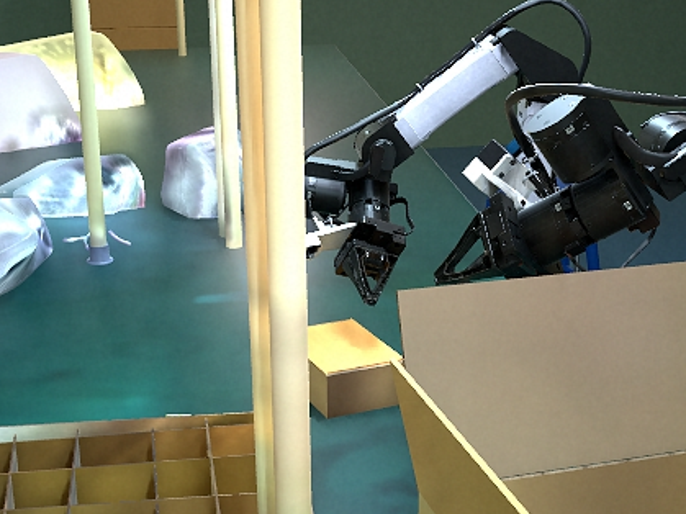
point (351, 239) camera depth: 165.1 cm
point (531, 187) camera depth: 115.6 cm
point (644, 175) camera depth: 110.1 cm
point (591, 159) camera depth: 105.8 cm
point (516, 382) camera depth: 96.2 cm
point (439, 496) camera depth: 85.4 cm
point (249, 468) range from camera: 133.0 cm
